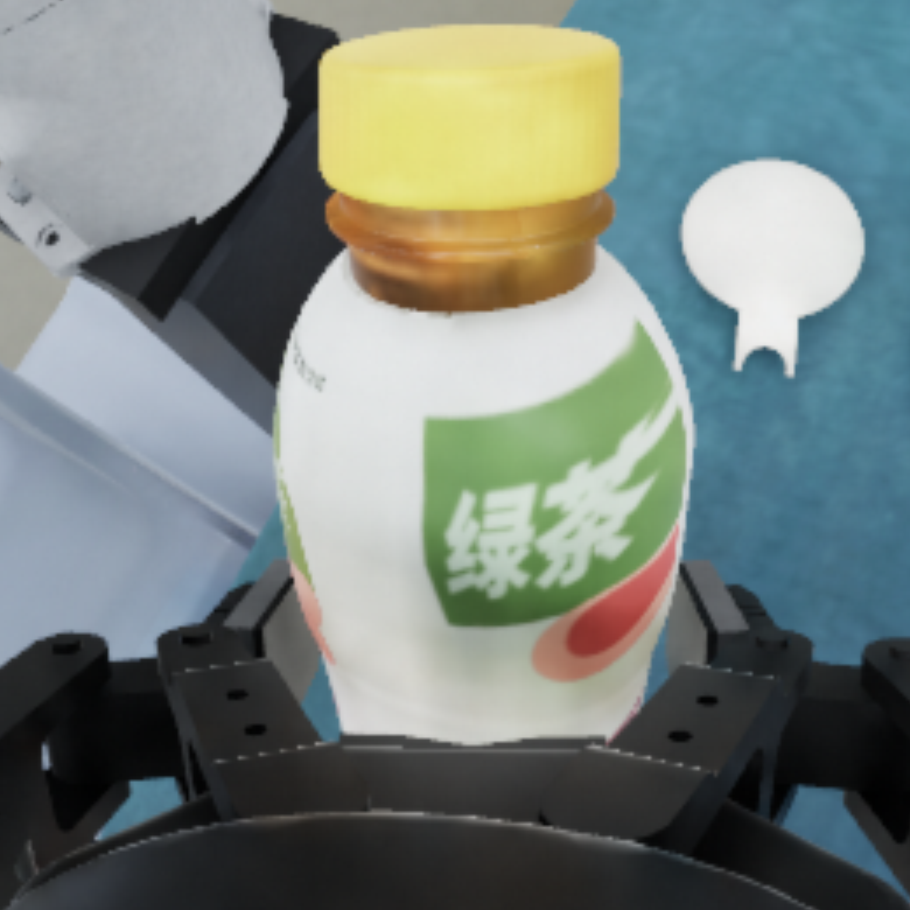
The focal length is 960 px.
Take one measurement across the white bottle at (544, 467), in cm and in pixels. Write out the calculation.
Real size: about 5.9 cm
Opposite edges: (277, 467), (692, 467)
Size in the image = 692 - 277 = 415 px
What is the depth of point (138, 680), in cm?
12.4
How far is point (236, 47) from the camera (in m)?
0.413
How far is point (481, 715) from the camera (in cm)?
13.8
